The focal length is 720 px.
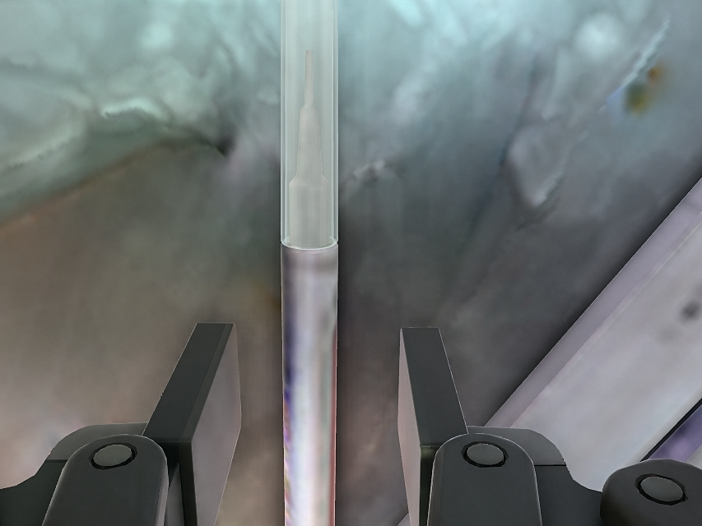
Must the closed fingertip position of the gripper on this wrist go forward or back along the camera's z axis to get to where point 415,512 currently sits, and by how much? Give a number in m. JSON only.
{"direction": "back", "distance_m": 0.030}

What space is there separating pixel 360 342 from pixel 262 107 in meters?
0.05

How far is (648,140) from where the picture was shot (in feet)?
0.43

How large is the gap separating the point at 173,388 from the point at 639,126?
0.09 meters

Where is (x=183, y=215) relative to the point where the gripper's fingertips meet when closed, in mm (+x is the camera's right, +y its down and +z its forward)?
(-26, -29, 6)

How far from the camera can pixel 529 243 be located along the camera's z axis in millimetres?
139

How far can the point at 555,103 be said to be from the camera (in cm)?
13.0

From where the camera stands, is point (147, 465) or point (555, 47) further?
point (555, 47)

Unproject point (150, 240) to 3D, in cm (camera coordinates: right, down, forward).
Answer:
(-3.9, -0.4, 13.9)

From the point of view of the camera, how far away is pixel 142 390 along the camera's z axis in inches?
5.90

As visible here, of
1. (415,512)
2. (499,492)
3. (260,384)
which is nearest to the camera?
(499,492)

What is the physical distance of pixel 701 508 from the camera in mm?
76

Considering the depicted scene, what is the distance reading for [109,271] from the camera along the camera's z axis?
0.14 meters

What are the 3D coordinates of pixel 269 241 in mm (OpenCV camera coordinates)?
(-16, -4, 139)

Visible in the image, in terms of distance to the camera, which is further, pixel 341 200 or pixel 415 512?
pixel 341 200

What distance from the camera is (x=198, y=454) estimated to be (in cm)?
9.7

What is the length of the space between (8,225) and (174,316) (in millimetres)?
36

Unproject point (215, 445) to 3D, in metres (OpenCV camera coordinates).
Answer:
(-0.020, 0.027, 0.108)

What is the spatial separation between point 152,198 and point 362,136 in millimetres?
41

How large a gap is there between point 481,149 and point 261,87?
4.2 centimetres

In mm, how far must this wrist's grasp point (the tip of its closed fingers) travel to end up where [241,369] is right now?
24

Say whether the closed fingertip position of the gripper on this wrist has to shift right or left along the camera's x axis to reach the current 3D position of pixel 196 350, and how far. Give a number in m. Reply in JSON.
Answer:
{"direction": "left", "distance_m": 0.019}

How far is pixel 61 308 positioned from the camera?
14.4 centimetres

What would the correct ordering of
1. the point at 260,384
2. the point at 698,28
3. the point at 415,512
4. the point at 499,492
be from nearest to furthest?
1. the point at 499,492
2. the point at 415,512
3. the point at 698,28
4. the point at 260,384

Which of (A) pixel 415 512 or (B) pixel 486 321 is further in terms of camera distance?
(B) pixel 486 321

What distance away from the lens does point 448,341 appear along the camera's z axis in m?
0.15

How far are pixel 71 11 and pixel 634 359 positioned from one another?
120 millimetres
